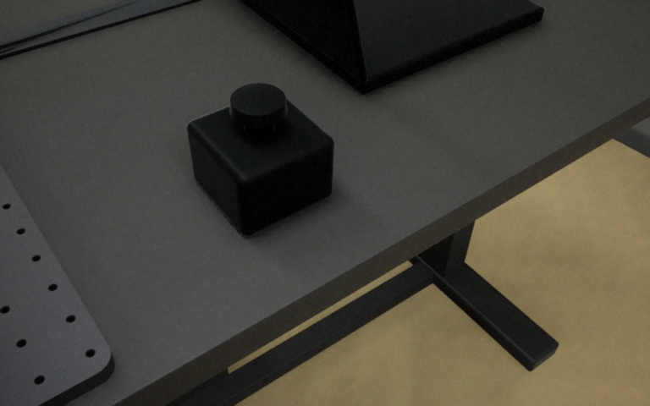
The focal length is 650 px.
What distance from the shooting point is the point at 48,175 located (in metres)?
0.508

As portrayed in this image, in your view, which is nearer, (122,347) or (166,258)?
(122,347)

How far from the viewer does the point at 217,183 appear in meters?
0.462

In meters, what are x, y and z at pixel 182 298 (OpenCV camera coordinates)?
(-0.094, 0.063, 0.427)

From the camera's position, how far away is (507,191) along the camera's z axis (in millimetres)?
534

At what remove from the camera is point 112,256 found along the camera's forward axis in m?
0.450

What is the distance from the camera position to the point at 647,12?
28.64 inches

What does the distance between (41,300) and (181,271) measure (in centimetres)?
8.9

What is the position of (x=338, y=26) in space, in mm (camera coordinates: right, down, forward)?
(12, -150, 553)

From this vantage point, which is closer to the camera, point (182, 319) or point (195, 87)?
point (182, 319)

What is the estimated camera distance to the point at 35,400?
35.9cm

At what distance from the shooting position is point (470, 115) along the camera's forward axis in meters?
0.580

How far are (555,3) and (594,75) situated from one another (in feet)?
0.478

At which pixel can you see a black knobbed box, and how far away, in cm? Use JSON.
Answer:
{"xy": [277, 172], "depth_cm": 43.9}

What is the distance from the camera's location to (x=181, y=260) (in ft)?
1.476

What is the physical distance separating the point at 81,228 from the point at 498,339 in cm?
94.4

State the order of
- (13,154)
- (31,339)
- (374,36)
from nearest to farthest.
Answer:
(31,339) → (13,154) → (374,36)

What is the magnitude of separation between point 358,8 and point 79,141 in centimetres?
31.6
